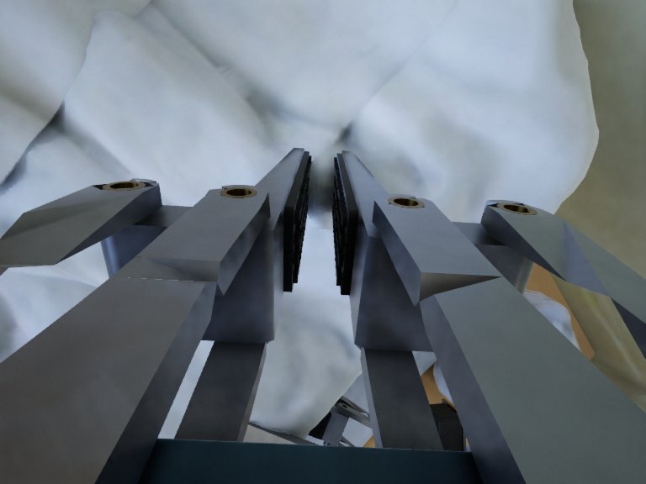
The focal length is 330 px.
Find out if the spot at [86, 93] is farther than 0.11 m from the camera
Yes
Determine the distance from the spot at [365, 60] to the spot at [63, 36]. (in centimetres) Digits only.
12.5
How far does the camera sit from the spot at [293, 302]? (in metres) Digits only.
0.200
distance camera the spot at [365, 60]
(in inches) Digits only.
6.1
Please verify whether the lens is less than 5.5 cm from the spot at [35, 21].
No
